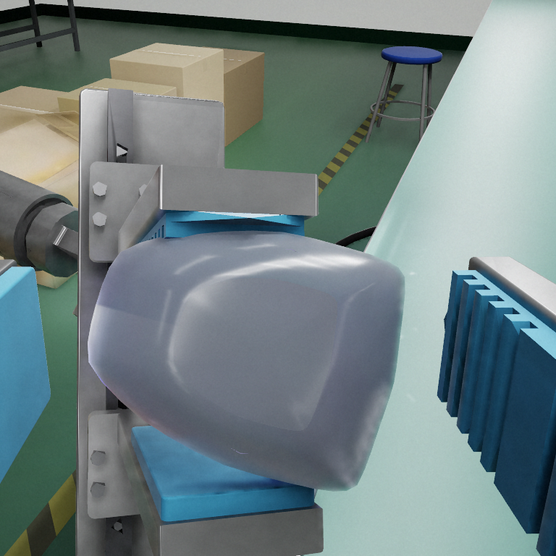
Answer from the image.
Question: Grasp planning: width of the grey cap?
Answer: About 41 millimeters.

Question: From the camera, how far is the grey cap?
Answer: About 69 millimeters.

